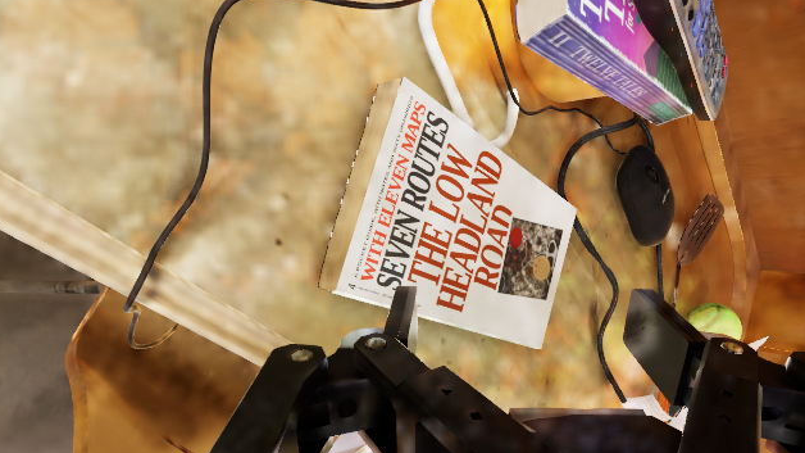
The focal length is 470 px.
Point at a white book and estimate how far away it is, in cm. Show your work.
Location: (468, 202)
Edges: (428, 319), (479, 133)
Span in the image = √((479 - 428)² + (319 - 133)²) = 193 px
True span ≈ 10.5 cm
Distance = focal length × true span / span in the image = 470 × 10.5 / 193 = 25.6 cm
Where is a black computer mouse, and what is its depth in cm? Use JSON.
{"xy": [644, 204], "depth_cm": 42.3}
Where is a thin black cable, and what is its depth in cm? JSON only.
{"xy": [160, 240], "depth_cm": 17.0}
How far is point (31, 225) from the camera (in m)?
0.152
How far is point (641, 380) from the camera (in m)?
0.513
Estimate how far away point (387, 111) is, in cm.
21.9
